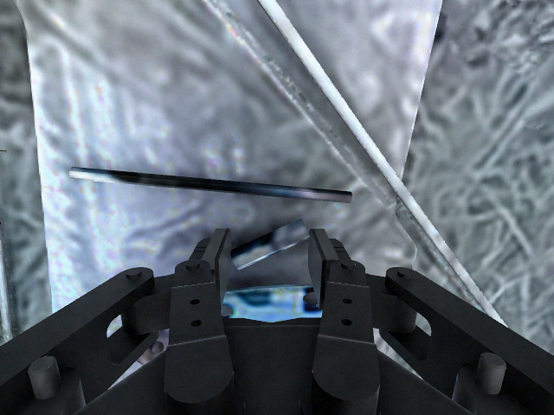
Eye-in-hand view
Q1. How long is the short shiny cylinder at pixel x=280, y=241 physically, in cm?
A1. 3.8 centimetres

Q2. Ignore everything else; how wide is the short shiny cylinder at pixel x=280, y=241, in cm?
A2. 1.0 centimetres

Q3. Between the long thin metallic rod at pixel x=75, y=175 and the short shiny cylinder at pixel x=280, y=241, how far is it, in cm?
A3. 9.9 centimetres

